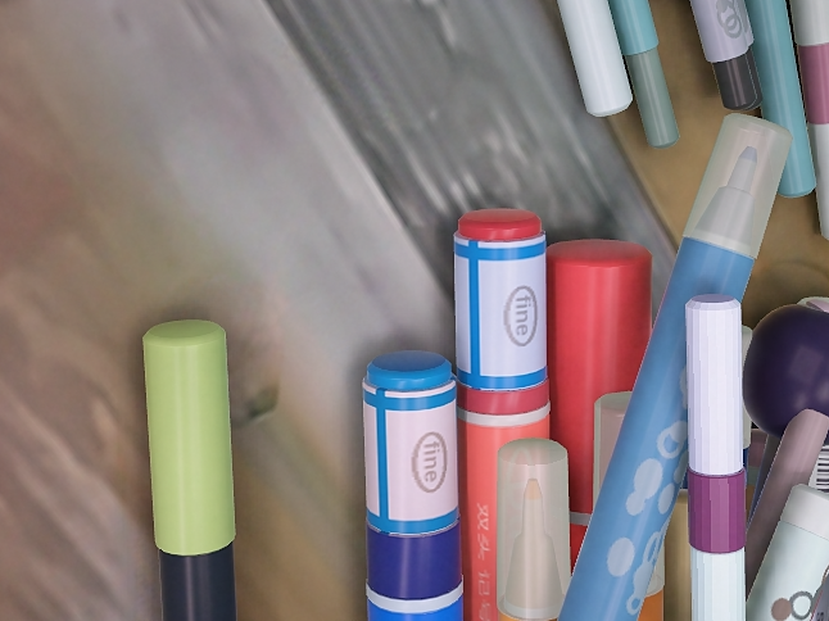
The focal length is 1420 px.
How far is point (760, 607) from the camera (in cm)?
24.7
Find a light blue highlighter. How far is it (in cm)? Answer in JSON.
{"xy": [732, 198], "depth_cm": 22.9}
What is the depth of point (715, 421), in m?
0.22
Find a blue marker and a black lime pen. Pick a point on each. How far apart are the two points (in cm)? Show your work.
Blue marker: pixel (415, 413), depth: about 23.4 cm
Black lime pen: pixel (191, 395), depth: about 21.9 cm
Gap across the image: about 3.4 cm
Depth gap = 23.4 - 21.9 = 1.5 cm
Distance = sqrt(gap across the image^2 + depth gap^2) = sqrt(3.4^2 + 1.5^2) = 3.7 cm
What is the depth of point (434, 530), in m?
0.24
